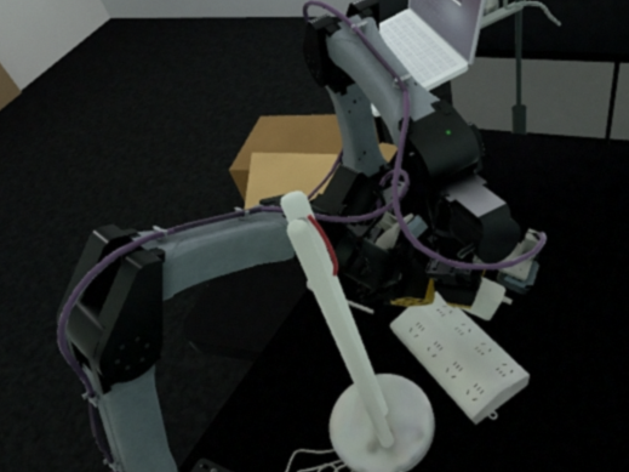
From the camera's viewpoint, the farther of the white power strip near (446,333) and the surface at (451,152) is the white power strip near (446,333).
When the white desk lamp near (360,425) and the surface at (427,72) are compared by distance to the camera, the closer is the white desk lamp near (360,425).
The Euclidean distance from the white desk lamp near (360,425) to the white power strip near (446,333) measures 18.6 centimeters.
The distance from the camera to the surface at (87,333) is 54.4 centimeters.
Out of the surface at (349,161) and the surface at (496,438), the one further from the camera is the surface at (349,161).
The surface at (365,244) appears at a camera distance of 76.0 centimeters.
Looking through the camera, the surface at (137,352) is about 55.2 centimeters away.
